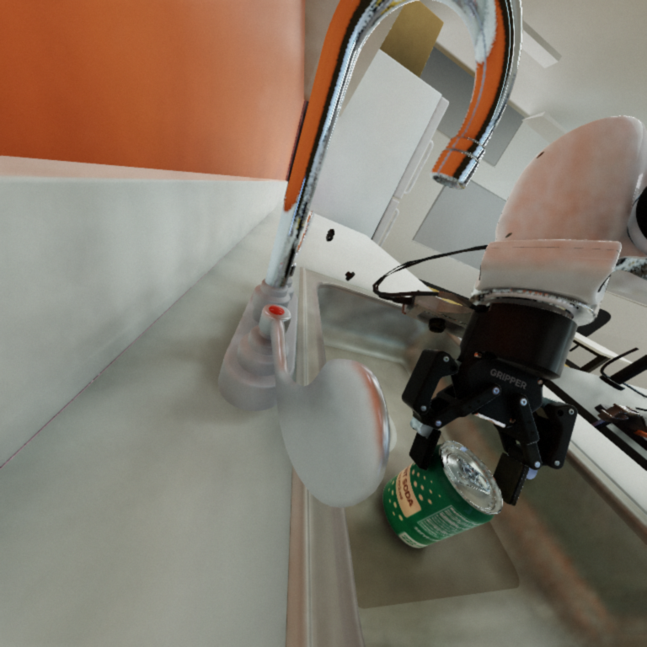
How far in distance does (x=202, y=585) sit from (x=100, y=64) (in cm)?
23.1

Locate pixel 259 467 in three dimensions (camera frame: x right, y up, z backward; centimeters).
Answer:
(-3.6, -8.1, -11.6)

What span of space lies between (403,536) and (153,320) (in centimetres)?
30.1

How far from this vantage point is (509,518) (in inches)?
10.11

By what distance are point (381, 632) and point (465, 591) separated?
99mm

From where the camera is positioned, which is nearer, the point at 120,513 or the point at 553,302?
the point at 120,513

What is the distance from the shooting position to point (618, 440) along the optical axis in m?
0.352

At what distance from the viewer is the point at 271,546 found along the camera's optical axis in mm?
93

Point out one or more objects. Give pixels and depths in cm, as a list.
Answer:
- faucet handle [351,423]: 3.9 cm
- green soda can [459,499]: 16.0 cm
- faucet spout [355,26]: 9.6 cm

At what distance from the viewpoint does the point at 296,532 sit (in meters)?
0.099

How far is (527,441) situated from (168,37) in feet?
1.307

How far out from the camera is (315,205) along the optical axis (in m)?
1.384

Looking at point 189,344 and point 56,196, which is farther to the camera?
point 189,344

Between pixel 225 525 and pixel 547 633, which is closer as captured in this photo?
pixel 225 525

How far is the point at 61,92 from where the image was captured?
8.5 cm

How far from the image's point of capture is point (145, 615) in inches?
2.75

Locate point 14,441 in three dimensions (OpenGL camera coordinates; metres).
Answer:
(-0.129, -0.049, -0.086)

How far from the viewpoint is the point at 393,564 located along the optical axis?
0.189 m
